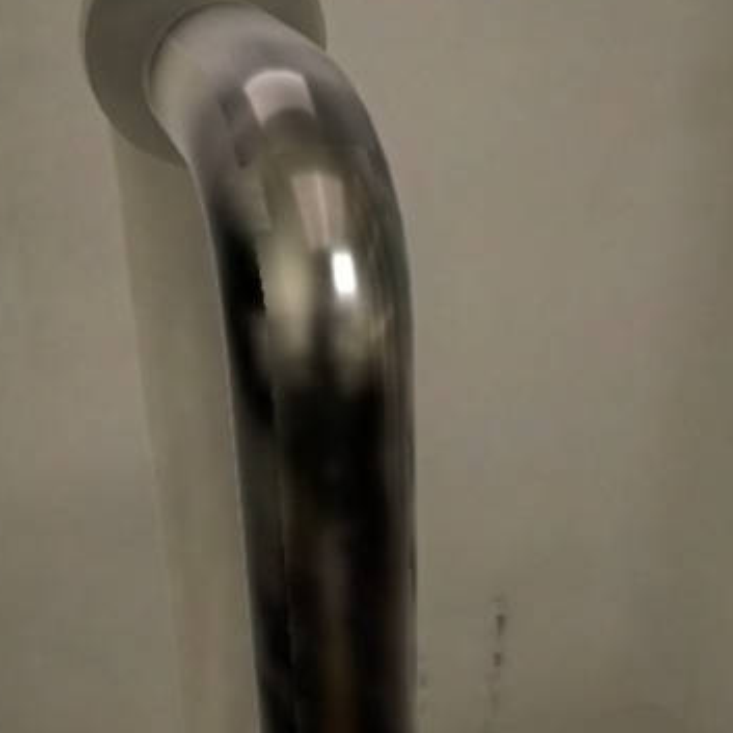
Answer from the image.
Along the camera's viewing axis, the point at (243, 289) is 0.105 m out.
Measured from the camera, the point at (252, 574) is 0.121 m away.
From where the picture was taken, the point at (293, 46) is about 0.113 m away.
The point at (256, 540) has a depth from the camera of 0.118 m.
